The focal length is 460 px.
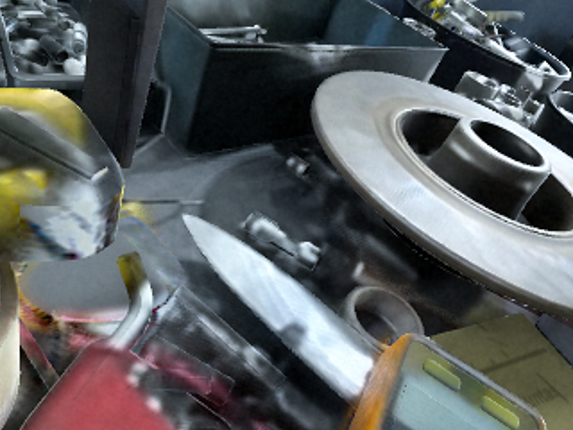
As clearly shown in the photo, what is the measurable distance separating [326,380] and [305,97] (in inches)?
9.19

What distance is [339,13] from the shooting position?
56.1 centimetres

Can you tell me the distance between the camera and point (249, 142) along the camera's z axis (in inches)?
14.08

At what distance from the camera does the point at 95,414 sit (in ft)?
0.501

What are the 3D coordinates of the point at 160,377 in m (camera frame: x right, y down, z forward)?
(-0.047, 0.061, 0.169)

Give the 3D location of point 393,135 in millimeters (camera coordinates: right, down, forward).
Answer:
(70, -52, 305)

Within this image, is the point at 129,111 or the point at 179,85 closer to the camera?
the point at 129,111

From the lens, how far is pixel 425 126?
0.374m

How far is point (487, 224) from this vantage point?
0.256 metres

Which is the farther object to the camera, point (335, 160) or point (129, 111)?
point (335, 160)

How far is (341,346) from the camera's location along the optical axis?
0.725 feet

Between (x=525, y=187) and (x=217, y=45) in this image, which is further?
(x=525, y=187)

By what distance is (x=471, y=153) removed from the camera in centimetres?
29.9

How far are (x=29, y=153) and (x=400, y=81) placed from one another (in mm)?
330

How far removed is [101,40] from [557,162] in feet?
1.208

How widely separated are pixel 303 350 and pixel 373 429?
0.056 metres

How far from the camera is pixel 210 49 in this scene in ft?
0.898
